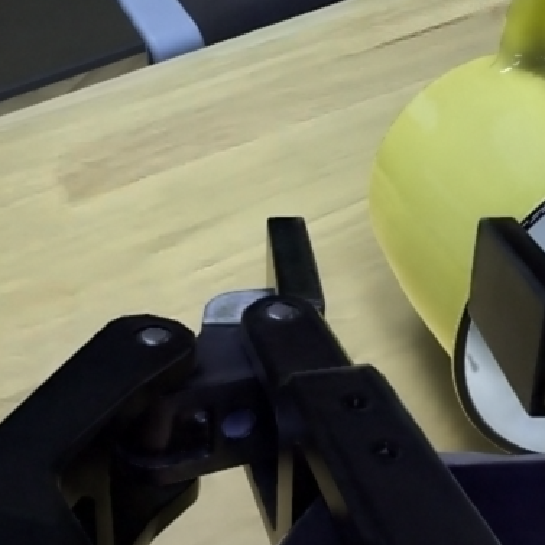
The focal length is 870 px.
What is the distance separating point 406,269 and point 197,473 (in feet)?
0.442

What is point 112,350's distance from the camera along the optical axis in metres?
0.115

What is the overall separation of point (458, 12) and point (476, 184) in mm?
294

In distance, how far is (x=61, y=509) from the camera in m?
0.088

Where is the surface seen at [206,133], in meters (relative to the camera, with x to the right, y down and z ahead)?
(-0.033, -0.069, 0.428)

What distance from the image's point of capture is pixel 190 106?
454 millimetres

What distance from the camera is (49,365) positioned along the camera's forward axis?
31.7 cm

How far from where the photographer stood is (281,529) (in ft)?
0.371

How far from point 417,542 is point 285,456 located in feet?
0.099

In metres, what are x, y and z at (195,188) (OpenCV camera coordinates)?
(-0.035, -0.038, 0.391)

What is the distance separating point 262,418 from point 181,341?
0.057ft

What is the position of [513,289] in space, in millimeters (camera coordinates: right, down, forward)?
(41, 3, 150)

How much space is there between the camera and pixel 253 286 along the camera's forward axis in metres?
0.331

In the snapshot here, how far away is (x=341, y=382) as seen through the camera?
10.1 cm

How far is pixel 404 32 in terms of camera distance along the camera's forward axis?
0.474m

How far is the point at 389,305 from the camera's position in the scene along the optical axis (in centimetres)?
31.0
